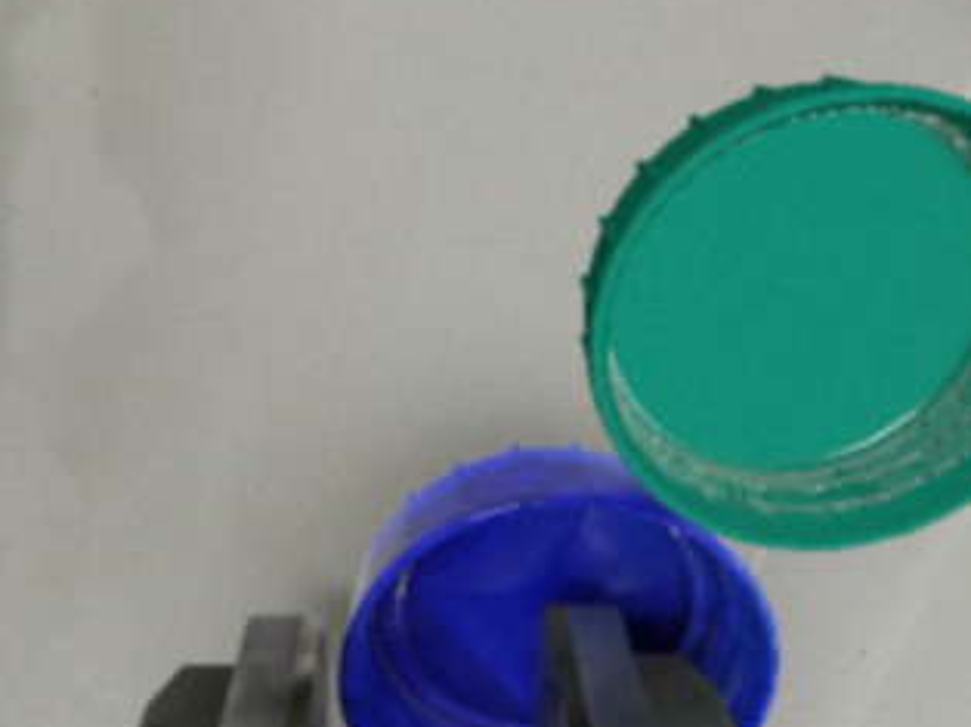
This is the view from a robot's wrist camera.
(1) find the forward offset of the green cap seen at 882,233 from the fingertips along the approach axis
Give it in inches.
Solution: 0.5in
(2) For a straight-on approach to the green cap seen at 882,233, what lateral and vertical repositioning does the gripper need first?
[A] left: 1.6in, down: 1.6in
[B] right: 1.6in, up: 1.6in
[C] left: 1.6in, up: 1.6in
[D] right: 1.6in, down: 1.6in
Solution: B
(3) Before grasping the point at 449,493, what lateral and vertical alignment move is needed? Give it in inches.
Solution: right: 0.0in, up: 0.6in
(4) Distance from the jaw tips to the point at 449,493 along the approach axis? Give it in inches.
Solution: 0.3in
